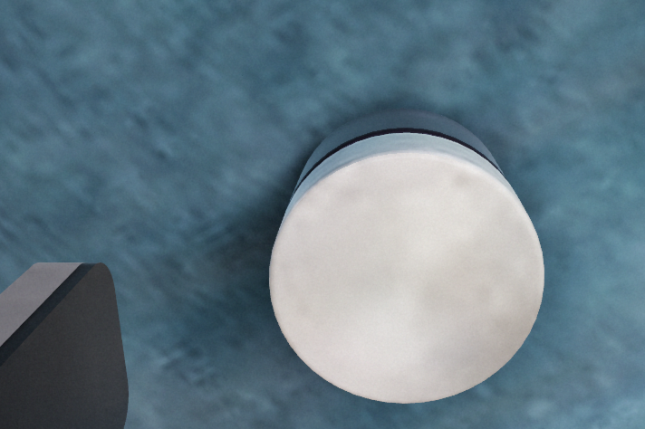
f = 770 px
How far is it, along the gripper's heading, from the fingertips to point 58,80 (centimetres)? 5.7 centimetres
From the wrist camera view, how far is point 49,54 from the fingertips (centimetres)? 8.7 centimetres
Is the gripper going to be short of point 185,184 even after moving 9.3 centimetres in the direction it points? no
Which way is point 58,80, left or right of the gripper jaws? left
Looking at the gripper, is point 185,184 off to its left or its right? left
